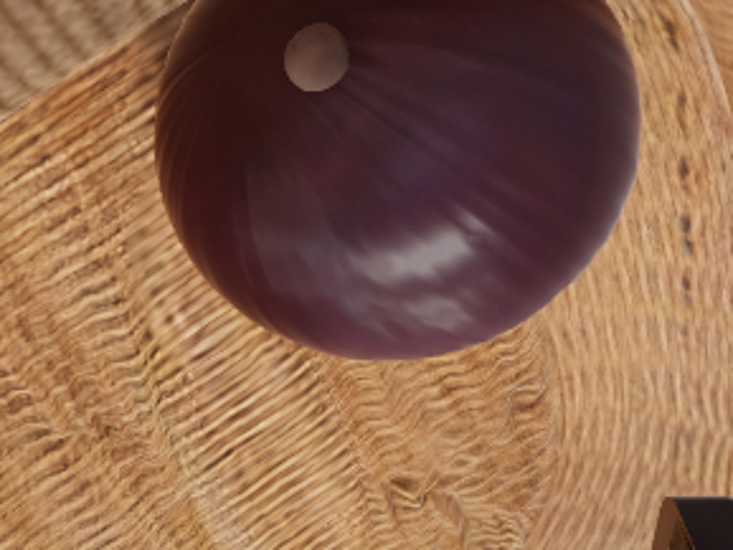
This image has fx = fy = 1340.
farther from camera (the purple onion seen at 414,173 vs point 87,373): Point 87,373.
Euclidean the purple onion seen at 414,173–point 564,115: 26 mm.
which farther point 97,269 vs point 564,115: Point 97,269.
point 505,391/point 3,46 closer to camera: Point 3,46.
